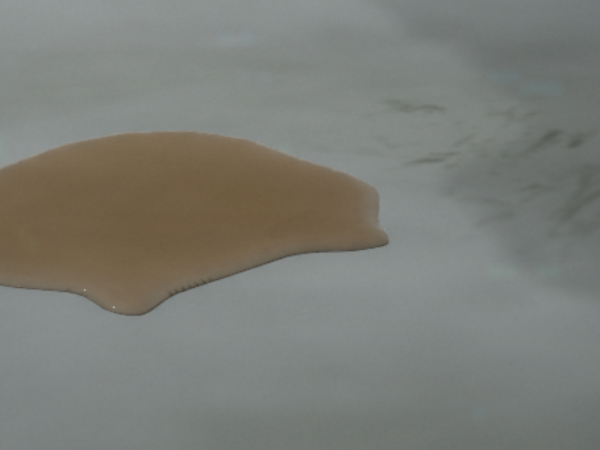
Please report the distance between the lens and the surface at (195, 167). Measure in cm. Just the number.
35.3
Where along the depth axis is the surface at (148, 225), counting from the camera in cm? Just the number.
32.9
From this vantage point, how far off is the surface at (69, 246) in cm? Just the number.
32.3
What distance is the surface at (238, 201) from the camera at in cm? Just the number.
33.8
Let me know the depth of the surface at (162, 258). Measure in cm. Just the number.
31.7
